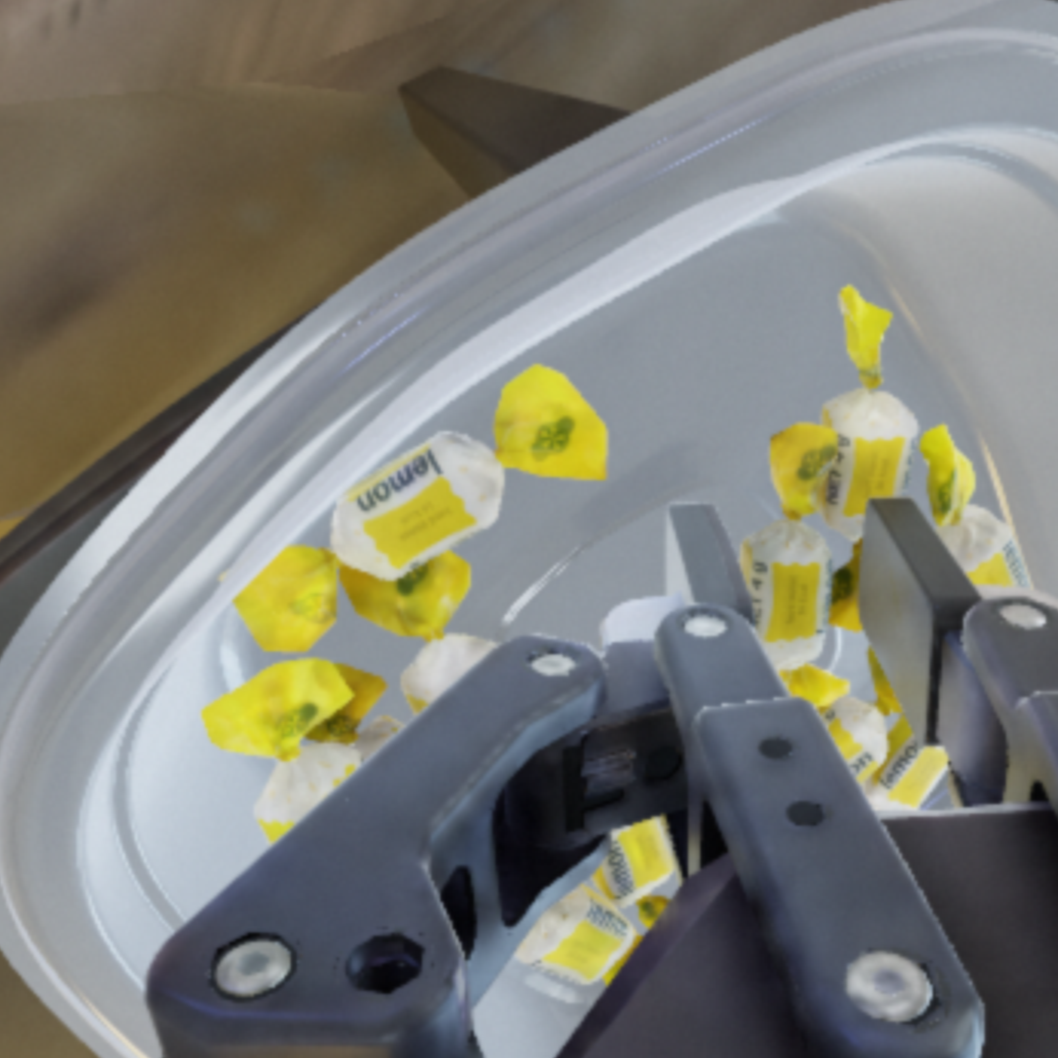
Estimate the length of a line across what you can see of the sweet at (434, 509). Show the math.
Actual size ≈ 5.8 cm
Opposite edges: (250, 633), (589, 407)
Size in pixels = √((589 - 250)² + (633 - 407)²) = 407 px
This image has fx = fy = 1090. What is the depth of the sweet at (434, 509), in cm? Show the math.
Distance = focal length · actual size / size in pixels = 1090 · 5.8 / 407 = 15.5 cm
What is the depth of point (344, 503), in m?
0.153
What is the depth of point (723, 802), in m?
0.094
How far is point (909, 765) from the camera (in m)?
0.204
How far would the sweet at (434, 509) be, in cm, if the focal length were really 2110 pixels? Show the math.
Distance = focal length · actual size / size in pixels = 2110 · 5.8 / 407 = 30.1 cm
